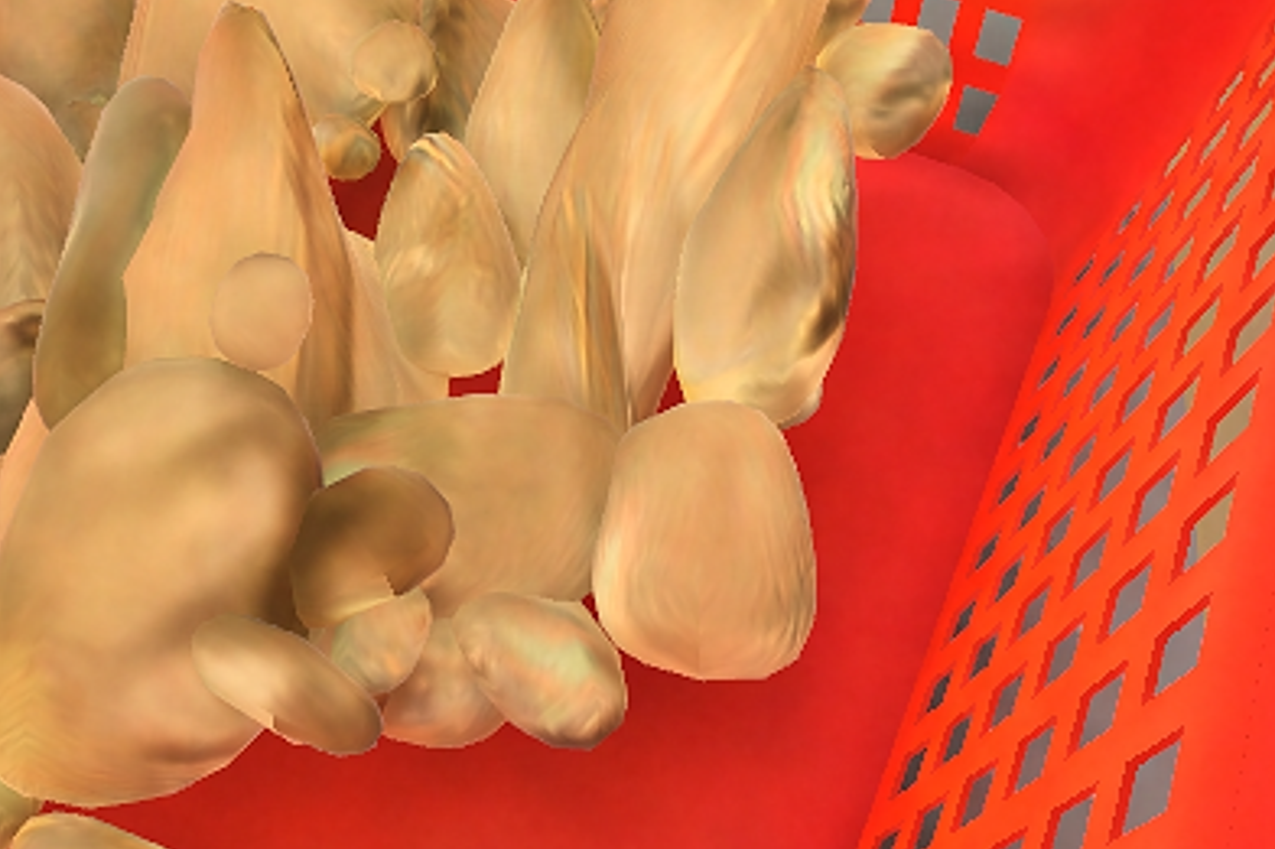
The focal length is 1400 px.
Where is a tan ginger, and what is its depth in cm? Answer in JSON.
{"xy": [548, 483], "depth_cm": 15.0}
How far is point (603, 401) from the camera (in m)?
0.158
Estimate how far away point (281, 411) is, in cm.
14.4
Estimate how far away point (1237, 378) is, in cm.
11.1
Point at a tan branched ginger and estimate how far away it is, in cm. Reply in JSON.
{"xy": [95, 648], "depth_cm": 12.9}
